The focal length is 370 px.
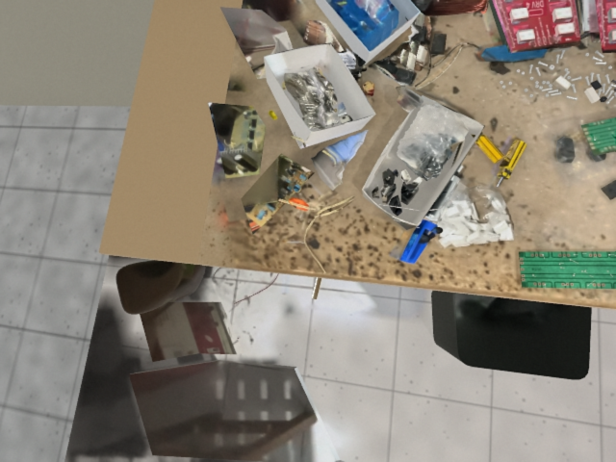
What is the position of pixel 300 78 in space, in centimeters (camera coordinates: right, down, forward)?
(-1.2, -25.9, 62.6)

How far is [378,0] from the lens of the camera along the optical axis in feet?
2.027

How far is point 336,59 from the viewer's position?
0.594 m

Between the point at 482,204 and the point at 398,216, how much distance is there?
0.125 meters

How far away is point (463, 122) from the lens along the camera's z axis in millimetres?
540

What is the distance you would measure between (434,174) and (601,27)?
1.073 ft

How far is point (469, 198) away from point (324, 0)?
400 mm

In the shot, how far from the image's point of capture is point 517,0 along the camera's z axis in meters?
0.568

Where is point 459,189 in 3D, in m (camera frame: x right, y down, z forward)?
(0.233, -0.064, 0.567)

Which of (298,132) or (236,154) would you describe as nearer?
(298,132)

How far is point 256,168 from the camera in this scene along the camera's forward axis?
64.2 centimetres

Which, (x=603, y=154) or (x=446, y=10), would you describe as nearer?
(x=603, y=154)

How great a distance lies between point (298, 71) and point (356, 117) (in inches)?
5.40

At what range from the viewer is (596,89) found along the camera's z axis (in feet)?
1.833

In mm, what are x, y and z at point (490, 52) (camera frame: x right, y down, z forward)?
(295, -288, 596)

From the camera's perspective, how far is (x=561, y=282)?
1.672ft

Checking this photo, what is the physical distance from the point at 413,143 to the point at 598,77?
0.302 meters

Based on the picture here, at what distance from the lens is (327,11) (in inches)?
25.21

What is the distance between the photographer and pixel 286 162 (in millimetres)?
633

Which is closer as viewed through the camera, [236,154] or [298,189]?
[298,189]

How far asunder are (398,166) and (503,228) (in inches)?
7.11
